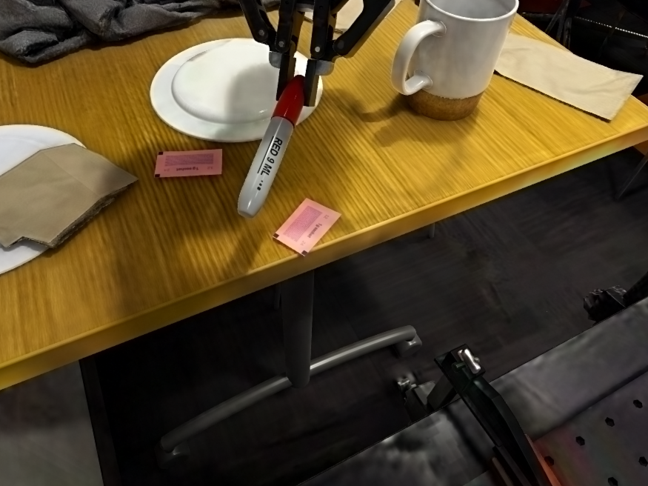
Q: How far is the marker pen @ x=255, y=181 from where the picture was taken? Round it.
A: In this image, the depth of the marker pen @ x=255, y=181 is roughly 35 centimetres.
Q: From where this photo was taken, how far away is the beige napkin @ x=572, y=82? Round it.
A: Seen from the camera, the beige napkin @ x=572, y=82 lies at a depth of 56 centimetres.
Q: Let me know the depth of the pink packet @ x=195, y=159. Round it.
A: The pink packet @ x=195, y=159 lies at roughly 45 centimetres from the camera.
